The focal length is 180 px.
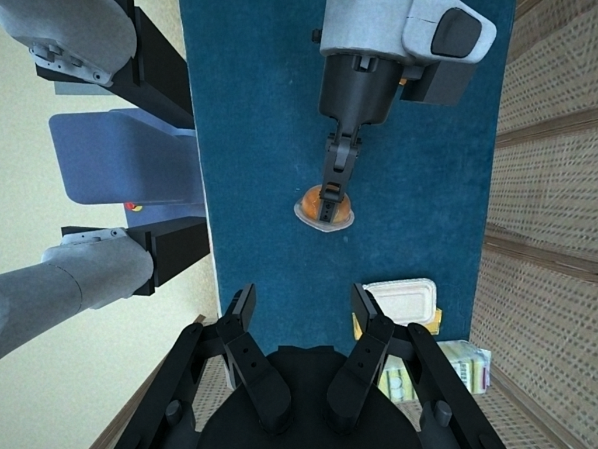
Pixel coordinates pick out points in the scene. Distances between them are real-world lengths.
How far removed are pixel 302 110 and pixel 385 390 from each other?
0.715m

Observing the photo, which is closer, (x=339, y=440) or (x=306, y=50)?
(x=339, y=440)

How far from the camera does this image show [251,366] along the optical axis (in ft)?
0.271

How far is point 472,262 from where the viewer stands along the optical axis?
472 mm

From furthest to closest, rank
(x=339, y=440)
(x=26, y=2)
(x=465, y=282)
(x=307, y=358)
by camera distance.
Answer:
(x=465, y=282) → (x=26, y=2) → (x=307, y=358) → (x=339, y=440)

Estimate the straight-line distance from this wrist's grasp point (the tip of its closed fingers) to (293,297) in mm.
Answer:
350

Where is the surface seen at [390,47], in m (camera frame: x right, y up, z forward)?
(0.069, 0.133, 0.134)

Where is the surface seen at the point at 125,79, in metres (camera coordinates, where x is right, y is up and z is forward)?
(-0.373, 0.311, 0.383)

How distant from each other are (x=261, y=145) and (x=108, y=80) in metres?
0.342

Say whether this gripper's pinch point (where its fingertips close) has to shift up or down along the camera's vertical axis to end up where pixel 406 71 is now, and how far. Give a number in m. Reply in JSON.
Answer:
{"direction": "up", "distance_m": 0.197}

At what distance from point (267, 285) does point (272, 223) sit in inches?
6.67

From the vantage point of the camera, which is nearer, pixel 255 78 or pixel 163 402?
pixel 163 402

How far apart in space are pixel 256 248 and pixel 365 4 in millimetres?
431

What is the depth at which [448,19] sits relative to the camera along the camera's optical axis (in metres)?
0.125

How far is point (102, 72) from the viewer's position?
1.236 ft

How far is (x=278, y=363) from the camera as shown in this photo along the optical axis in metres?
0.090

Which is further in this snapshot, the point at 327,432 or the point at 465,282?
the point at 465,282

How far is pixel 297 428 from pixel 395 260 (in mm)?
476

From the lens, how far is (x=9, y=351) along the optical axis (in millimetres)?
249

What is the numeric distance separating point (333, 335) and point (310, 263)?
0.223 metres

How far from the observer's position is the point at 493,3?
14.83 inches

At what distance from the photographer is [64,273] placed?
1.012ft

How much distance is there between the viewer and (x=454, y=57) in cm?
13.7

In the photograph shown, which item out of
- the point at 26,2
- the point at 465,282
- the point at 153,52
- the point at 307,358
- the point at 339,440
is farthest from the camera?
the point at 465,282

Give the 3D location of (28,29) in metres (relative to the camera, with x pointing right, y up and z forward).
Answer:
(-0.452, 0.325, 0.298)

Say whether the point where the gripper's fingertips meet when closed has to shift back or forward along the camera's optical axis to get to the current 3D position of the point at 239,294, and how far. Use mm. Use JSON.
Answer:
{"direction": "back", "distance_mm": 19}

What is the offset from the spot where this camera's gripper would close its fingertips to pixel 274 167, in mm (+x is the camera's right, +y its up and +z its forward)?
(-64, 196, 264)
